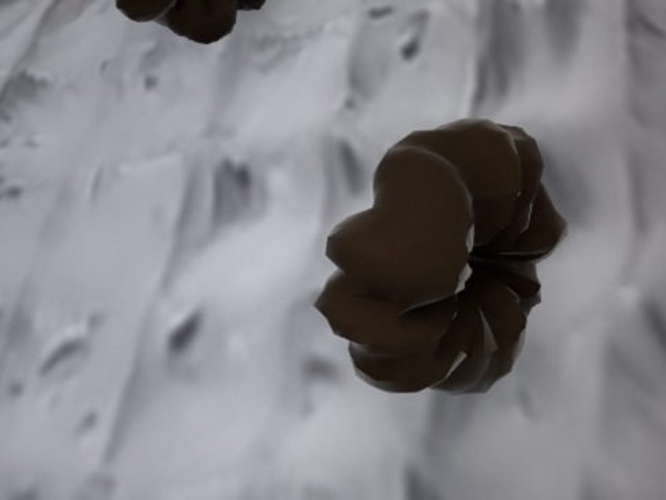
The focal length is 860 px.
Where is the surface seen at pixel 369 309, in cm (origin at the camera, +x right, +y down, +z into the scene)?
(0.5, 0.9, 12.6)

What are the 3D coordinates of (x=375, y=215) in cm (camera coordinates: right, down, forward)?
(0.6, -0.5, 13.0)

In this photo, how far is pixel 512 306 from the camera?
146 mm

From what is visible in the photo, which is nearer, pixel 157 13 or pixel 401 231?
pixel 401 231

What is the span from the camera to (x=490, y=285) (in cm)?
14.7

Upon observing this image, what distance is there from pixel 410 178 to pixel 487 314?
0.099ft

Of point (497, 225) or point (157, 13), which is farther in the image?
point (157, 13)

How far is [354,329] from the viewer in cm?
12.6

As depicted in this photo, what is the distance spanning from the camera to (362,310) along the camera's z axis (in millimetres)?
127

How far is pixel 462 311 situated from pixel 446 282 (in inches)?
0.53

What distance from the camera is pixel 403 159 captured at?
13.2cm

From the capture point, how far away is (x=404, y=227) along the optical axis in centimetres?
12.4

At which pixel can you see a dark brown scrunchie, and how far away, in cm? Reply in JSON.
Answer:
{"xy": [434, 284], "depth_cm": 12.3}

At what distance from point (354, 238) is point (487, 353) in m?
0.032

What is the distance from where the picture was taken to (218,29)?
207mm

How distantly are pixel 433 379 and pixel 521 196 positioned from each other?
1.32 inches

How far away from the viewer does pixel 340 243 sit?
127mm

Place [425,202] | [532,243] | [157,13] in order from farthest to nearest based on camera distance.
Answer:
[157,13] > [532,243] > [425,202]
